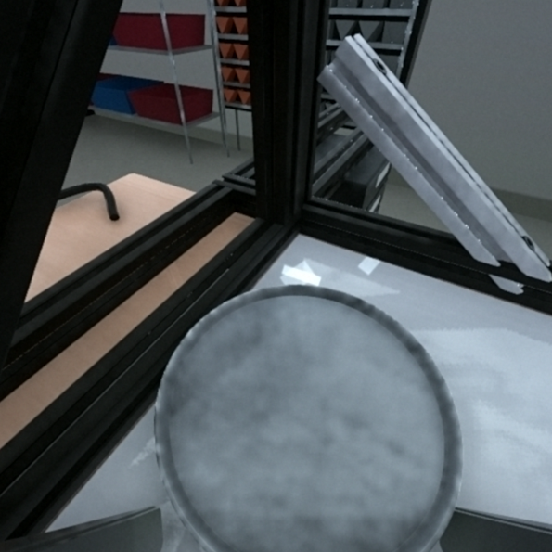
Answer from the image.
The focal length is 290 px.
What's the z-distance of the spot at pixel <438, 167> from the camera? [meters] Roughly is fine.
It's 0.14 m away.
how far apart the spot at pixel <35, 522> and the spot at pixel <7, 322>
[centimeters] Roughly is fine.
Somewhere around 7 cm.
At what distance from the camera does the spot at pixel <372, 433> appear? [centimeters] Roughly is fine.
Around 8 cm.
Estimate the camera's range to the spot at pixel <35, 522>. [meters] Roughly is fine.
Around 0.08 m.
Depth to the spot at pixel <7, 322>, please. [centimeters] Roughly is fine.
Maybe 6 cm.
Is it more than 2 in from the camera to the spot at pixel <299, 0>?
yes
